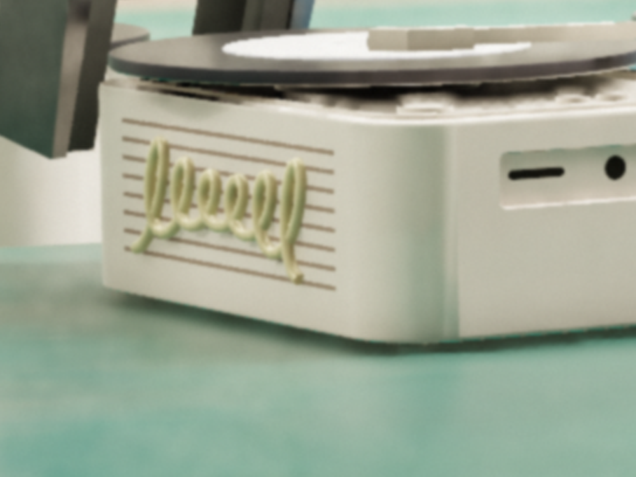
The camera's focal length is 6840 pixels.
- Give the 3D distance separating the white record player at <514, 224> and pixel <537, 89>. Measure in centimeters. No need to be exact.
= 7
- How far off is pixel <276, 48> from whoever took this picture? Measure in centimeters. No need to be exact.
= 133
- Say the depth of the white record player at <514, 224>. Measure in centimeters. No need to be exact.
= 126
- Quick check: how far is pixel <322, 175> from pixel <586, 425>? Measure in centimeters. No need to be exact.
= 13
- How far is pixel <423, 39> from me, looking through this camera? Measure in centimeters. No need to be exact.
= 129
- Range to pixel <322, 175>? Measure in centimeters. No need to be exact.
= 127
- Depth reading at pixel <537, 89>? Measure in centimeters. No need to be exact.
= 132
